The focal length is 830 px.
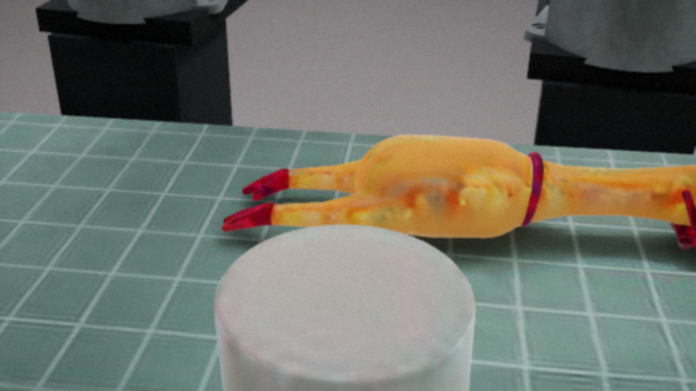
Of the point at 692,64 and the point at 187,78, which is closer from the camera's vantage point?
the point at 692,64

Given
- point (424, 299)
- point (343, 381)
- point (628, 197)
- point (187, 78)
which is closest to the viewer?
point (343, 381)

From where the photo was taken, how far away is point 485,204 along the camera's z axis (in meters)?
0.484

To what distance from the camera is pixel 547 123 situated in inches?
30.20

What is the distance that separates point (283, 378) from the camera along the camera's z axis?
0.167 m

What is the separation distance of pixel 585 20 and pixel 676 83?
0.320 ft

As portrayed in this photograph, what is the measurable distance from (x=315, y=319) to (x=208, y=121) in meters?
0.777

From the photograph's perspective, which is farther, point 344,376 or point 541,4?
point 541,4

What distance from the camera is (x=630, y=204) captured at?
494mm

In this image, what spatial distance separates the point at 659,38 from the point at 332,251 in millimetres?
599

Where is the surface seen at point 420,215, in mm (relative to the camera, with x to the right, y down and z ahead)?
(42, 12, 486)

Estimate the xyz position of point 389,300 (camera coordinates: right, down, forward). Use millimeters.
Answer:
(9, 24, 187)

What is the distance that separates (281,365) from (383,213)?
1.053 ft

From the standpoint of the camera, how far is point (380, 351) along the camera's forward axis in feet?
0.563

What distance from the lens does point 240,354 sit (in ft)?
0.566

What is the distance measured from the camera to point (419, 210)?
1.589 ft

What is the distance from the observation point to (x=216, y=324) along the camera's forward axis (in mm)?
182
